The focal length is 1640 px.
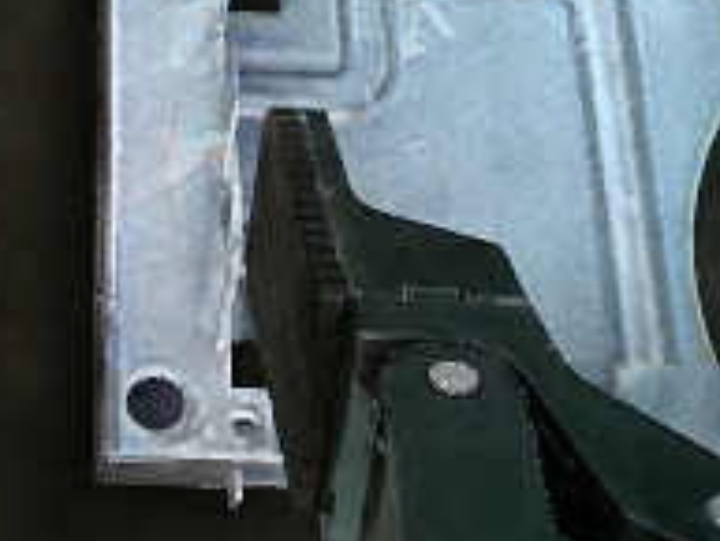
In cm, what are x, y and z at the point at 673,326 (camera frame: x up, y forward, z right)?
(-0.9, 28.2, 5.0)

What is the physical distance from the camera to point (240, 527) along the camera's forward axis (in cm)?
25.5

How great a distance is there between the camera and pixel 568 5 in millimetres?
299

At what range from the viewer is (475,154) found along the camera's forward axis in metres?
0.285

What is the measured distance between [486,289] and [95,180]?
0.144 meters

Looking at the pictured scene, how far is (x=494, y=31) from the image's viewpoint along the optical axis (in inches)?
11.57

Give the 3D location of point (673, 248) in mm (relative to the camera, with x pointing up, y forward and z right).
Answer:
(4, 287, 51)

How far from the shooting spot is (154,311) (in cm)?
23.9

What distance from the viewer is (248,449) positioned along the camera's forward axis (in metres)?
0.235

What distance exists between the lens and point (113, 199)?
244 mm

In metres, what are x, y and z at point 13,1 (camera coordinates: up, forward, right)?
(0.046, 0.277, -0.059)

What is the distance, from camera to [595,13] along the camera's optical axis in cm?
29.8

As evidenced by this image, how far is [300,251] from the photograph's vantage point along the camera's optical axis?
0.141 metres
